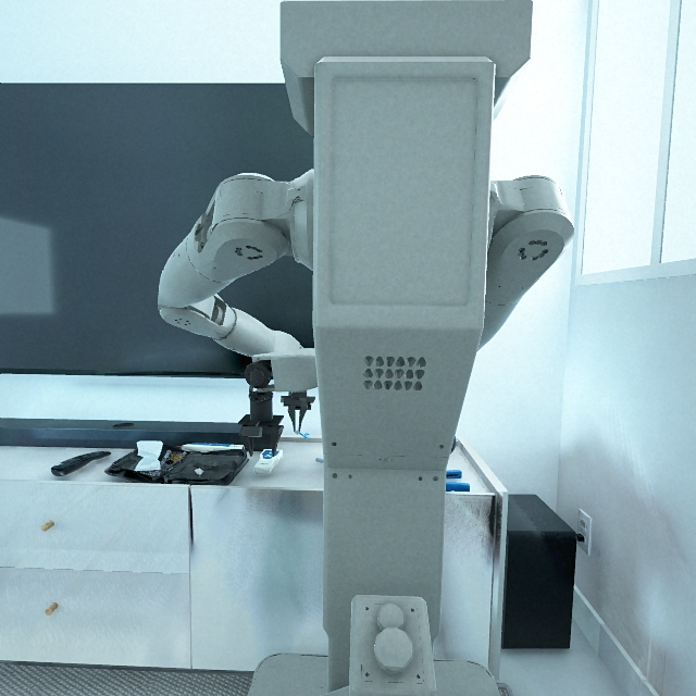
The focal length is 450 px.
sensor-to-pixel x=269, y=600 distance (millimetres): 1054
the black remote control at x=71, y=462 depth value (millimetres): 1142
the black open tool pouch at x=216, y=468 camera distance (millimetres): 1182
range to the white wall socket at x=585, y=526 (millimetres): 1410
pixel x=444, y=649-to-pixel x=28, y=311 depth gap (millimetres): 476
range the black remote control at x=71, y=462 to pixel x=157, y=542 (millimetres): 320
